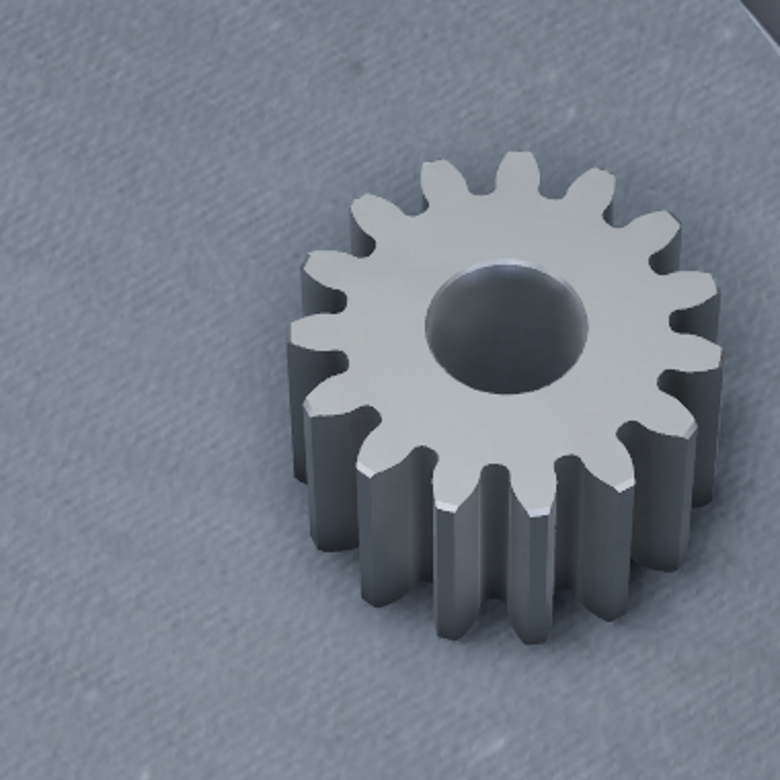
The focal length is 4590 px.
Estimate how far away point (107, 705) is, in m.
0.449
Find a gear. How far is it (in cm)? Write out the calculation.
Location: (530, 374)
Opposite edges: (496, 189), (523, 642)
Size in pixels = sqrt((523 - 496)**2 + (642 - 189)**2) = 454 px
True size ~ 4.4 cm
Depth = focal length * true size / size in pixels = 4590 * 4.4 / 454 = 44.5 cm
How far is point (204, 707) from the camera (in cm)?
44.9
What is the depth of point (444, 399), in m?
0.438
